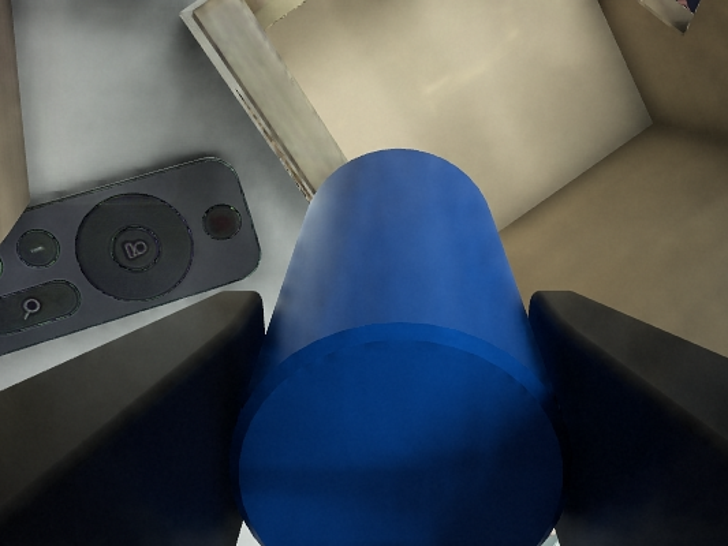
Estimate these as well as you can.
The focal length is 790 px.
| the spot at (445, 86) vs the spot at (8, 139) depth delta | 4.8 cm |
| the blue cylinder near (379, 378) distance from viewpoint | 6.2 cm |
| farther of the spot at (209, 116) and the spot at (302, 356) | the spot at (209, 116) |
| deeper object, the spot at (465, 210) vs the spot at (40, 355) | the spot at (40, 355) |
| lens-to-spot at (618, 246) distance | 25.0 cm |
